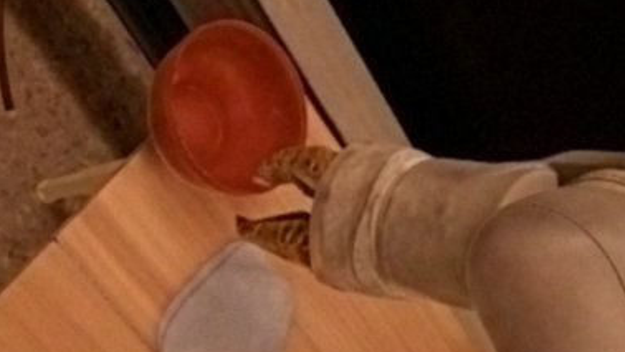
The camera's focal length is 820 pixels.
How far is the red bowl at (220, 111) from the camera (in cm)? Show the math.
Actual size ≈ 14.5 cm
Opposite edges: (227, 20), (227, 196)
Size in pixels = 196 − 20 = 176 px
Distance = focal length × actual size ÷ size in pixels = 820 × 14.5 ÷ 176 = 67.6 cm
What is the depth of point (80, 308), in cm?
63.4
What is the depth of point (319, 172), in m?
0.541
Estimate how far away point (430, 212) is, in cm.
42.6
